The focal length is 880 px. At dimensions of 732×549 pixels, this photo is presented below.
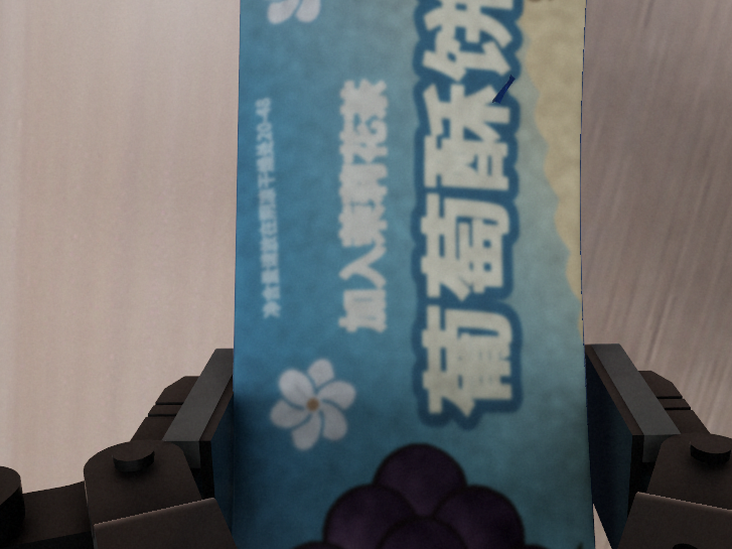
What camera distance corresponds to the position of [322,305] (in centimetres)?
13.4

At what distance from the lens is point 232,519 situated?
13.2cm

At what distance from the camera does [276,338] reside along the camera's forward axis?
0.133 meters

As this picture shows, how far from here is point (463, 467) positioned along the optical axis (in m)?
0.129

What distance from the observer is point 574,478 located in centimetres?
13.0

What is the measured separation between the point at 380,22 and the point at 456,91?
0.64 inches

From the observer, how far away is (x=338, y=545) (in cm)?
12.8

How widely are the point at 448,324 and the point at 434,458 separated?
2.0 cm

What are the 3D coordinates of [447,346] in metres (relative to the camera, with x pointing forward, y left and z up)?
(0.132, -0.012, -0.011)

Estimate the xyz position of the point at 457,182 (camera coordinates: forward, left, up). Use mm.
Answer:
(136, -14, 14)

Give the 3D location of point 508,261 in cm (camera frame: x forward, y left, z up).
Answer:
(13.4, -2.2, 0.2)

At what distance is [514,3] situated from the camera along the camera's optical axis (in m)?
0.136

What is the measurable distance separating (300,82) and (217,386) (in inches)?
1.92

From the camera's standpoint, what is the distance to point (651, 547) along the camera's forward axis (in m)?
0.082

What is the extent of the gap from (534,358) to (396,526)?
32 millimetres

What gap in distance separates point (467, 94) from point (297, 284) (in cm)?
4.0

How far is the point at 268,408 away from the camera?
0.434ft

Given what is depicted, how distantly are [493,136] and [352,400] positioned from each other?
46mm
